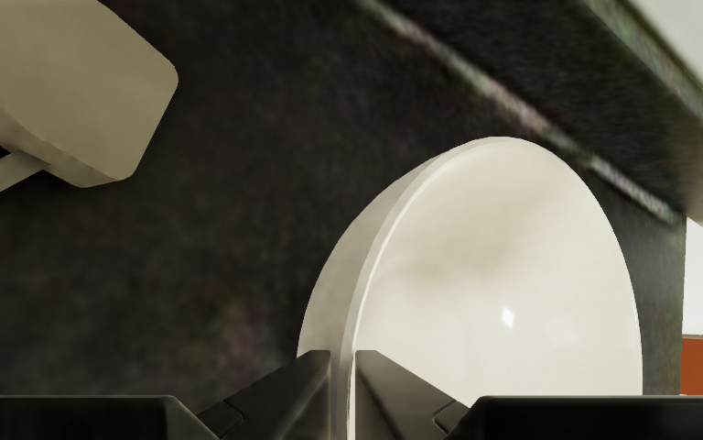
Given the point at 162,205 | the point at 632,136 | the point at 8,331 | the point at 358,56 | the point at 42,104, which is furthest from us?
the point at 632,136

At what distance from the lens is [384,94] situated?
0.666ft

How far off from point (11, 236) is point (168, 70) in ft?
0.170

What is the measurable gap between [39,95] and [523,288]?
5.70 inches

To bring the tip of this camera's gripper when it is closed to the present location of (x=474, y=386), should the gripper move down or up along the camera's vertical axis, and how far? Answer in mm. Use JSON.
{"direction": "down", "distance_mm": 23}

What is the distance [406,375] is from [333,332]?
0.022 meters

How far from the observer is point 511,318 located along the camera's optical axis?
184 millimetres

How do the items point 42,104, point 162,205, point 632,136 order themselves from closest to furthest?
point 42,104 < point 162,205 < point 632,136

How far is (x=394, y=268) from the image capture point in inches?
6.40

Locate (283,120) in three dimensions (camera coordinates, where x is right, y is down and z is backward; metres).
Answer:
(-0.021, -0.031, -0.175)

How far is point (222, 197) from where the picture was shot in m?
0.159

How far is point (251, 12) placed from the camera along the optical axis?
0.562 feet

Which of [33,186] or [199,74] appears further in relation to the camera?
[199,74]

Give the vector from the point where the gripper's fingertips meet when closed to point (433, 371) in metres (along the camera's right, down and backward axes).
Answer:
(0.027, 0.016, -0.064)

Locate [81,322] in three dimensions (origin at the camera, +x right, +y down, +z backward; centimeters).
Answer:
(-6.4, 2.4, -13.3)

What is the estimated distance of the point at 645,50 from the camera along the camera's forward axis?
0.220 meters

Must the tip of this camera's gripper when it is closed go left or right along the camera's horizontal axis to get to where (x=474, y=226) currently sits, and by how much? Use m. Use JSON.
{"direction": "right", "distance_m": 0.040}

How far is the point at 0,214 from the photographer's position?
12.5 centimetres

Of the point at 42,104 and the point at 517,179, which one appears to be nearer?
the point at 42,104

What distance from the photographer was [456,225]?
16.9 centimetres

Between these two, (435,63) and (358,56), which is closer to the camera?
(358,56)

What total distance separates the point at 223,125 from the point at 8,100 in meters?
0.067

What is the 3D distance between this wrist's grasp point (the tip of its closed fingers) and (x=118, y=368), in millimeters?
63

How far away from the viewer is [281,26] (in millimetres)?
178

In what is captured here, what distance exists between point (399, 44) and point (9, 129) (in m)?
0.142

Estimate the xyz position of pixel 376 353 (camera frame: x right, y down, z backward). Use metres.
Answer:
(0.005, 0.024, -0.101)
